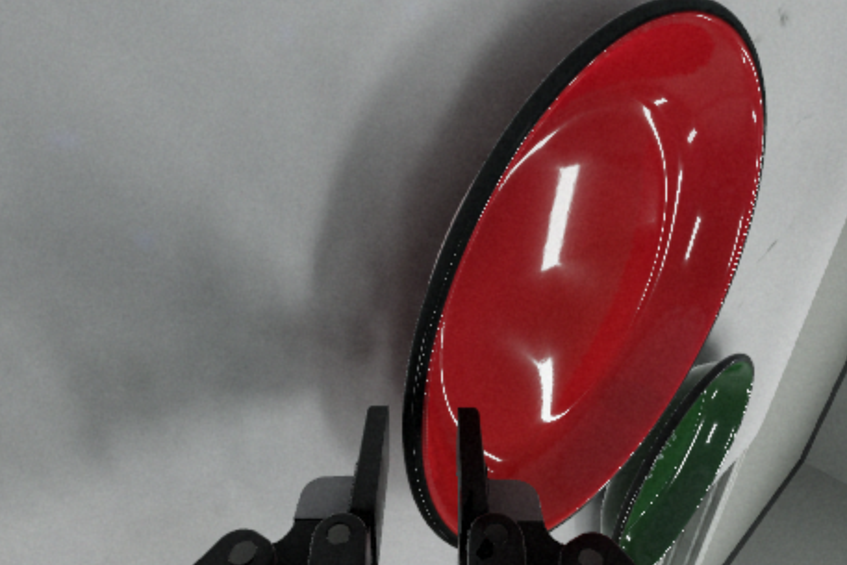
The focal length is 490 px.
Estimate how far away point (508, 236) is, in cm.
19.4
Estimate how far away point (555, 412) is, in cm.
27.3
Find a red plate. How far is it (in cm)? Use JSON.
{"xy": [621, 308], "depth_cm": 28.6}
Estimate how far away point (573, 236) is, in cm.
22.5
